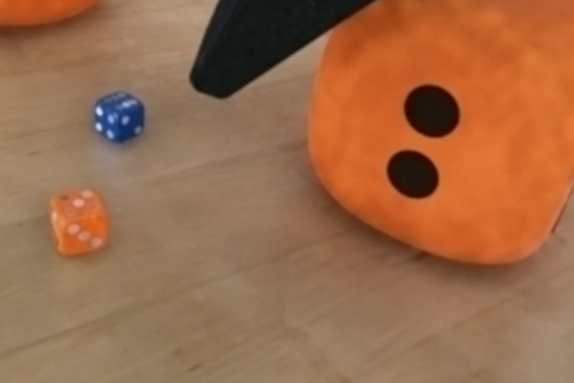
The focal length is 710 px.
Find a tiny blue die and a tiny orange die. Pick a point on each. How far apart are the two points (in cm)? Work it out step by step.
Tiny blue die: at (118, 115), depth ≈ 25.2 cm
Tiny orange die: at (79, 216), depth ≈ 20.1 cm
Gap in the image plane ≈ 3.0 cm
Depth gap = 25.2 - 20.1 = 5.1 cm
Straight-line distance = √(gap in the image plane² + depth gap²) = √(3.0² + 5.1²) = 5.9 cm
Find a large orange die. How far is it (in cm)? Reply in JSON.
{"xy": [469, 107], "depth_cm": 19.5}
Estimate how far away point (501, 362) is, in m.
0.19
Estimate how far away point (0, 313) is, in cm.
18.5
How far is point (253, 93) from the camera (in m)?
0.31
